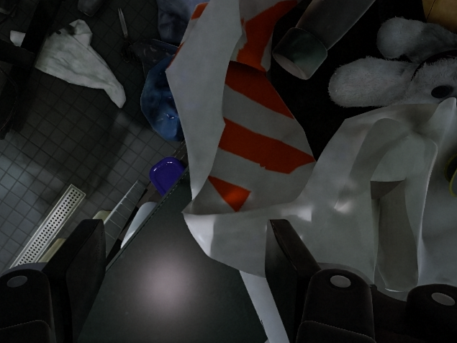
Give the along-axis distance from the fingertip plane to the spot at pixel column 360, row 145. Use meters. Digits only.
0.039
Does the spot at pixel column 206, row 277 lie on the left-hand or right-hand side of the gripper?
right
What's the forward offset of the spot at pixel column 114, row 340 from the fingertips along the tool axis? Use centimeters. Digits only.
24.6
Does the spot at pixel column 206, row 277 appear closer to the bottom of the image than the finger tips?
yep
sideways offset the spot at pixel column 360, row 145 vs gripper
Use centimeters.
right 7.8
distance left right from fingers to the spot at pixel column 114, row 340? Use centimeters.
left 9.4
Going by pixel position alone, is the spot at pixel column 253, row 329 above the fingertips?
nope
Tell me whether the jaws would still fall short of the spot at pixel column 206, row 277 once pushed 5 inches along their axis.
yep
